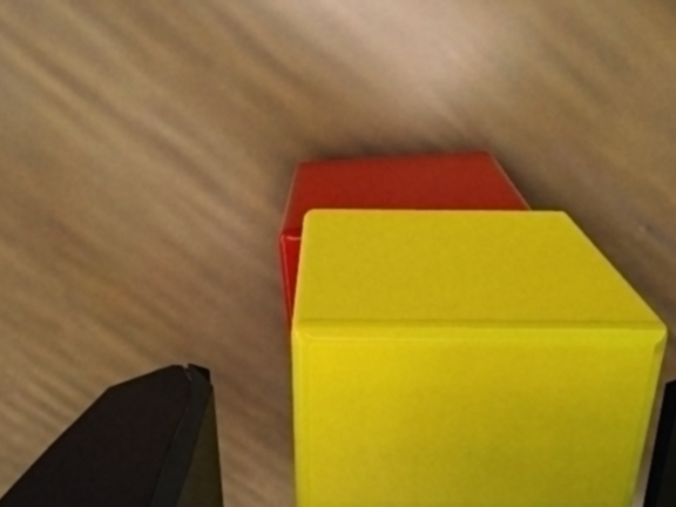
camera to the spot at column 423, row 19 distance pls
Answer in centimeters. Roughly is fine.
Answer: 10 centimeters
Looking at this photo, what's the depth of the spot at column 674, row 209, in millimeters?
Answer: 115 millimeters
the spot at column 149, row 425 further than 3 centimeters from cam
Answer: Yes
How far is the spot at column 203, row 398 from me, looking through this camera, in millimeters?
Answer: 76 millimeters
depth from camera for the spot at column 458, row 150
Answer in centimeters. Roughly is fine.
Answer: 11 centimeters
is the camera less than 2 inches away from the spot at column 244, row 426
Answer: No
